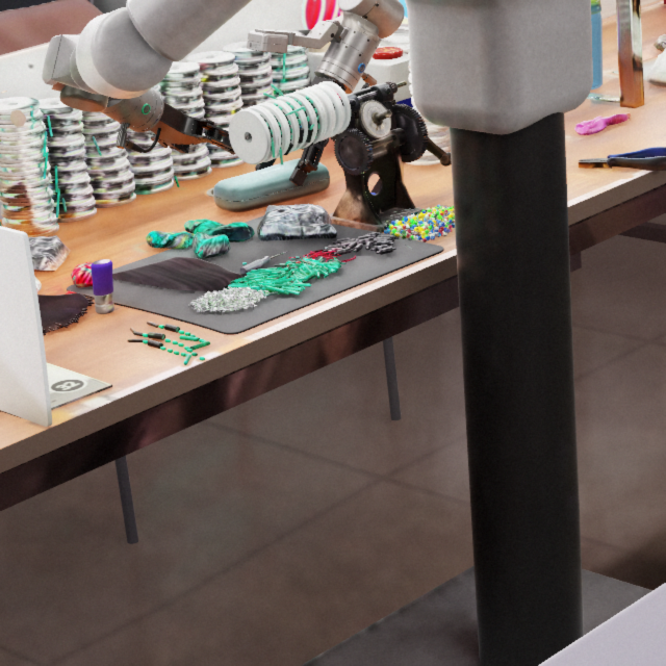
quick q: the surface at <536, 196> farther from cam than the surface at <210, 112>? Yes or no?
=> no
I want to know how far the surface at <280, 296> is from the surface at <536, 196>. Report lengths in cm. Round it.
=> 32 centimeters
What's the depth of the surface at <469, 445> in this frame (cm)? Round it.
=> 257 centimeters
If you stretched a string from the surface at <219, 189> straight to the surface at <74, 80>, how long would it be (cm)? Round it.
=> 38 centimeters
